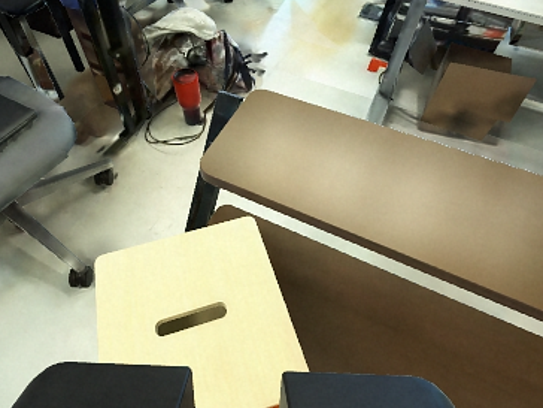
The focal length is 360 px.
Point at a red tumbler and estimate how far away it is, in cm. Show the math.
Location: (191, 117)
Endpoints: (182, 68), (196, 125)
Size in pixels = sqrt((196 - 182)**2 + (125 - 68)**2) = 59 px
True size ~ 24.5 cm
Distance from the camera = focal length * true size / size in pixels = 360 * 24.5 / 59 = 149.5 cm
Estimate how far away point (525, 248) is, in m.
0.31
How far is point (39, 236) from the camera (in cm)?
110.2
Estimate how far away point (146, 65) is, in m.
1.84
